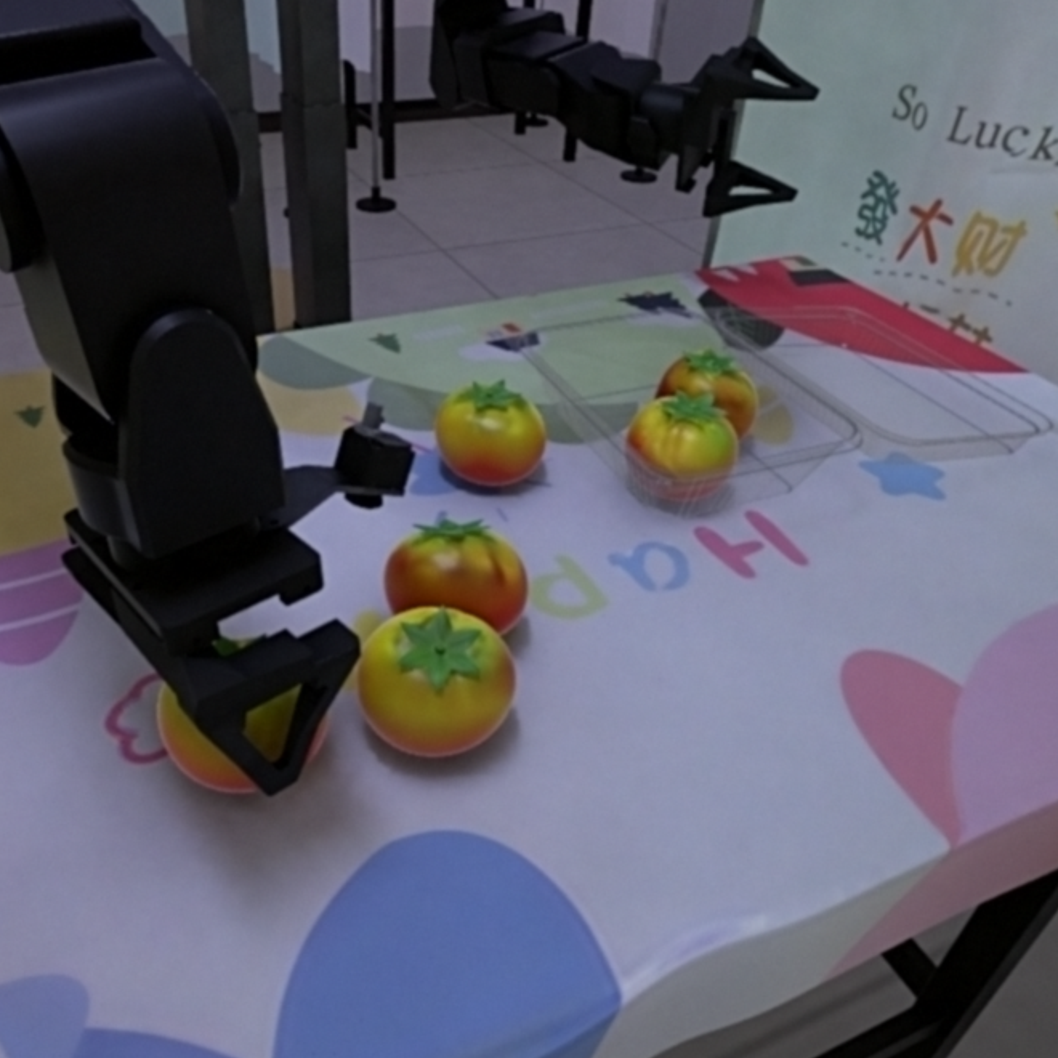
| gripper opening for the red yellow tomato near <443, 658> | 73 mm |
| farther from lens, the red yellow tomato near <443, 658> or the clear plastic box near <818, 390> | the clear plastic box |
